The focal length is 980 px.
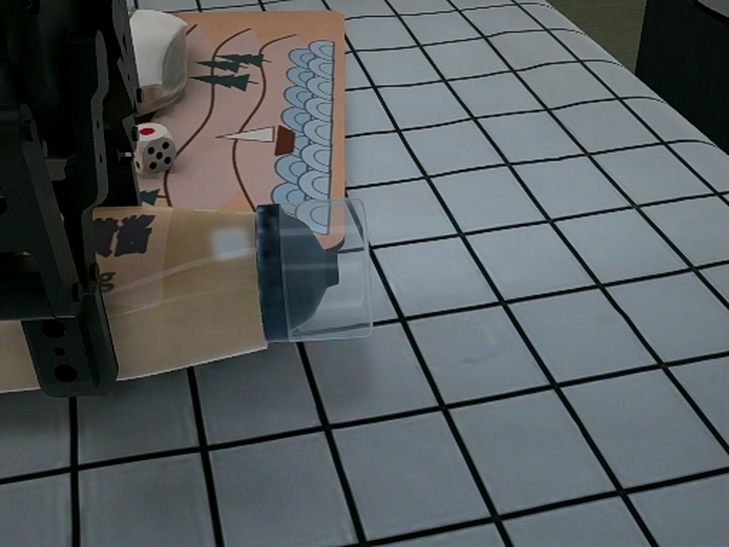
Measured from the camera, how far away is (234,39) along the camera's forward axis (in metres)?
0.557

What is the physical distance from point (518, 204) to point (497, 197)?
10mm

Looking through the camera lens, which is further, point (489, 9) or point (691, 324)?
point (489, 9)

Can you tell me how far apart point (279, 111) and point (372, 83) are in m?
0.058

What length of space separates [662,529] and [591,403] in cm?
5.1

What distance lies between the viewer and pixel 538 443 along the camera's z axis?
0.297m

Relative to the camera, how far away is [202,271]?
29.3cm

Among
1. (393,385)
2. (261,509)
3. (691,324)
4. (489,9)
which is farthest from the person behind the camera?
(489,9)

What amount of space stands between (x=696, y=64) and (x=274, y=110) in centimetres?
29.5

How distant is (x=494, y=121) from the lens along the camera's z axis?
0.472 m

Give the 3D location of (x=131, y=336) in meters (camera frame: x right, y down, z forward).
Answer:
(-0.068, 0.019, 0.288)

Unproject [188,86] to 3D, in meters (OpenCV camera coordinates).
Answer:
(-0.091, -0.097, 0.505)

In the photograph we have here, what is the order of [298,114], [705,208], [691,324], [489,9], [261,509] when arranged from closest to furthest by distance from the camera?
1. [261,509]
2. [691,324]
3. [705,208]
4. [298,114]
5. [489,9]

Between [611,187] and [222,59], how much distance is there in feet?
0.753

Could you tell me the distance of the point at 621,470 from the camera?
28.8 cm

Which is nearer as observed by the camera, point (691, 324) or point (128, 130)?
point (128, 130)

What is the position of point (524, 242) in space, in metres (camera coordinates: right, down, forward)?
(0.063, -0.012, 0.388)

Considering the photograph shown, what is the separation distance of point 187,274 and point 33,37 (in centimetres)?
8.7

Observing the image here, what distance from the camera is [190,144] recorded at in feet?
1.483

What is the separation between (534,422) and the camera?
0.305 meters

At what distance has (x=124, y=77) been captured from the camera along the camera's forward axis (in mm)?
295

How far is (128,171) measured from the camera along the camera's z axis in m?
0.327

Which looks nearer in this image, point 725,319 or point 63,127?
point 63,127
